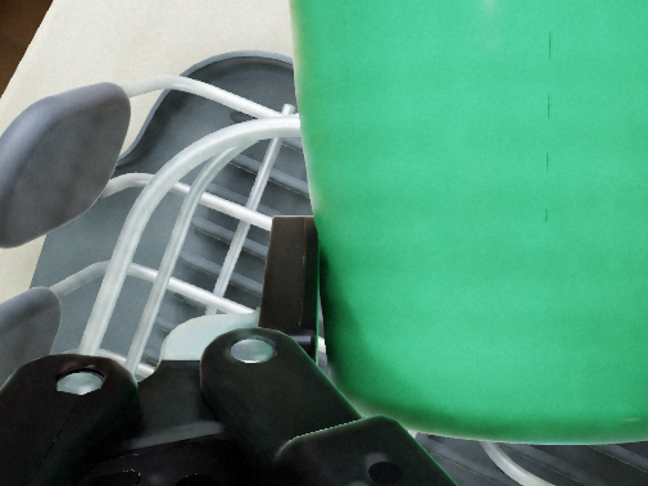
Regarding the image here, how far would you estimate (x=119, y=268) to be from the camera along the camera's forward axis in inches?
10.10

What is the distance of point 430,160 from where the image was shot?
0.429ft

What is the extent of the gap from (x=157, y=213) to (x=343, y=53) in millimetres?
228

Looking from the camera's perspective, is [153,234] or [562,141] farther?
[153,234]

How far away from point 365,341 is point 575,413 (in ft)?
0.09

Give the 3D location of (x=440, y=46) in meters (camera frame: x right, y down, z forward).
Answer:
(0.014, -0.023, 0.128)

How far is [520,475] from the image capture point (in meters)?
0.30

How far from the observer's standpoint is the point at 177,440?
0.378ft

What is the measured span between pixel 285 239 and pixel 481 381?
3.6cm

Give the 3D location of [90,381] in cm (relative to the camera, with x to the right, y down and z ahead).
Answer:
(-2.5, 1.5, 11.5)

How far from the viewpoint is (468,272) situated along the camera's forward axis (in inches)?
5.16

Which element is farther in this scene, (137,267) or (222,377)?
(137,267)

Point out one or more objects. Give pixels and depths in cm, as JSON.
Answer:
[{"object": "green cup", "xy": [456, 67], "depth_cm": 12.7}]

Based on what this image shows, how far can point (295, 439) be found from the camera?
0.326 feet

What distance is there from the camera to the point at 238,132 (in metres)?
0.24

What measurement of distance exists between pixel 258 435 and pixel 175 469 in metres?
0.01

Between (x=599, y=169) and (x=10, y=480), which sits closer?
(x=10, y=480)

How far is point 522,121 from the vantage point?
126mm
